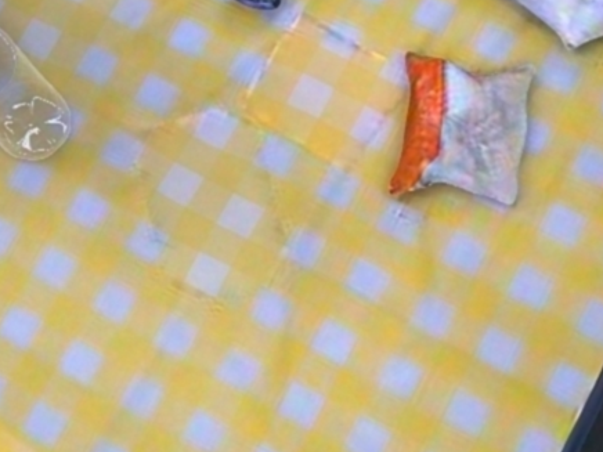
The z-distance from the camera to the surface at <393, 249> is one hundred thirty-nine centimetres.
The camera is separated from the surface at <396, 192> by one hundred thirty-seven centimetres.
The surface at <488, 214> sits one hundred thirty-nine centimetres from the camera.
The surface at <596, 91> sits one hundred forty-one centimetres from the camera.
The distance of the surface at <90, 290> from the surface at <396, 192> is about twenty-five centimetres.
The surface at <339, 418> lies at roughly one hundred thirty-six centimetres from the camera.
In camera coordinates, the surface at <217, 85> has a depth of one hundred forty-four centimetres.
